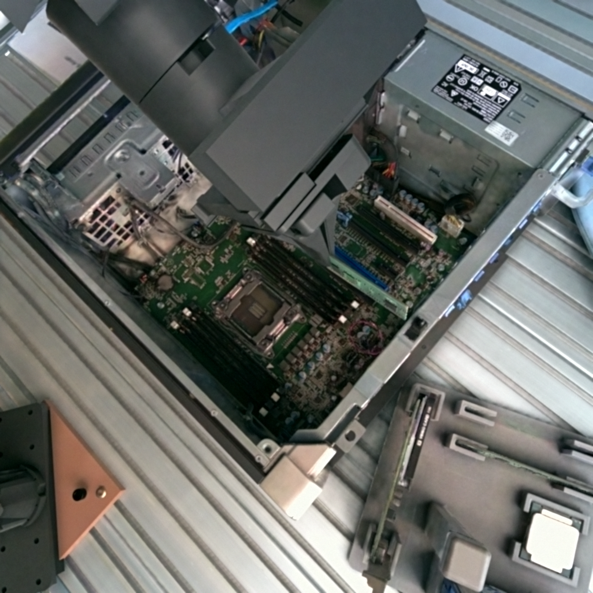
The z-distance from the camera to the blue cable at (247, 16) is 460 millimeters.
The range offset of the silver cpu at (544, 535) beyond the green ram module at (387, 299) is 122 millimeters.
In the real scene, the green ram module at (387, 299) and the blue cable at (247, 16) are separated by 368 millimeters, point to point.
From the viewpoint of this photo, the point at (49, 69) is 690 millimeters away.
